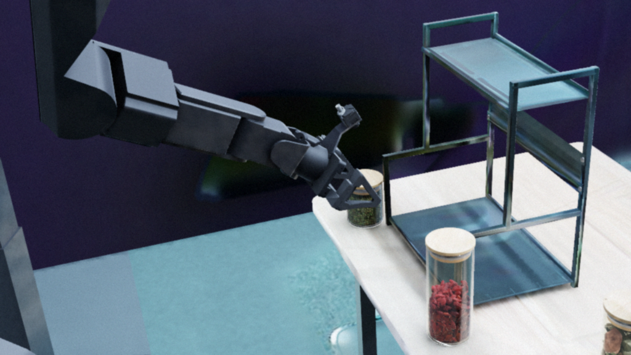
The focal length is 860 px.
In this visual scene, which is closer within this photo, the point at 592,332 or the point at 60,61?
the point at 60,61

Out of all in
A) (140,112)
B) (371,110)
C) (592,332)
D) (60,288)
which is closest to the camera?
(140,112)

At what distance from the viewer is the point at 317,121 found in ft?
8.550

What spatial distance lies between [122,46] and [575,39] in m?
1.324

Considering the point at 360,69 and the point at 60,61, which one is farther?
the point at 360,69

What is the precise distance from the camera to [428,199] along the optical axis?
1.605 m

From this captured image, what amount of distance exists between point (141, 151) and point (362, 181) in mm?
1321

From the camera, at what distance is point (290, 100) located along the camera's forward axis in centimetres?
254.9

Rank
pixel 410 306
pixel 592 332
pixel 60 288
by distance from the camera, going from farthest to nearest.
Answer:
pixel 60 288 → pixel 410 306 → pixel 592 332

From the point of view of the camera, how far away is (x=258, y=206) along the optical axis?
267.6cm

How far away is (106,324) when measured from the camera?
2.298 meters

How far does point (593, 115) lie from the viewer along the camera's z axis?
119.5cm

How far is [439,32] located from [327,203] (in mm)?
1102

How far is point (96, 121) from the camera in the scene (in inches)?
43.95

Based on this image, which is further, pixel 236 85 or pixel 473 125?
pixel 473 125

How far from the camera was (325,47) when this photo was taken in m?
2.508

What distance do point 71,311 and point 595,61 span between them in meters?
1.697

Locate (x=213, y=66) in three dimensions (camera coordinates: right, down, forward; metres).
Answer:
(-0.288, -0.312, 2.434)

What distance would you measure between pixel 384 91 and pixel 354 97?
0.307 ft

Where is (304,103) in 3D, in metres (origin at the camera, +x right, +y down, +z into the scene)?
(-0.034, -0.221, 2.566)

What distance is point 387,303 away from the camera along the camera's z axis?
1.323 meters

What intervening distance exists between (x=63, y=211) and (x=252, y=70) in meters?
0.682

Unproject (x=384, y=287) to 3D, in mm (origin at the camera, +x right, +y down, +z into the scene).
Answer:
(109, 174, 1362)
